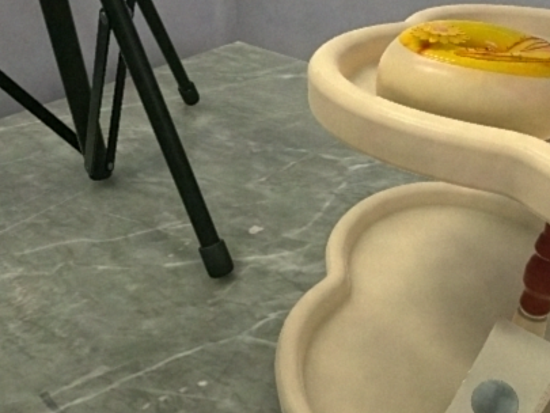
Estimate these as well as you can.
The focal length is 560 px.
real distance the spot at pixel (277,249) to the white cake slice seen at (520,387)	7.7 inches.
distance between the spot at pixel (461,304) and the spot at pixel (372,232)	3.3 inches.
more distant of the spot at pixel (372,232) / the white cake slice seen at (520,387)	The spot at pixel (372,232).
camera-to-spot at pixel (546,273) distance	10.3 inches.
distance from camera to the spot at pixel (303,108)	22.2 inches.
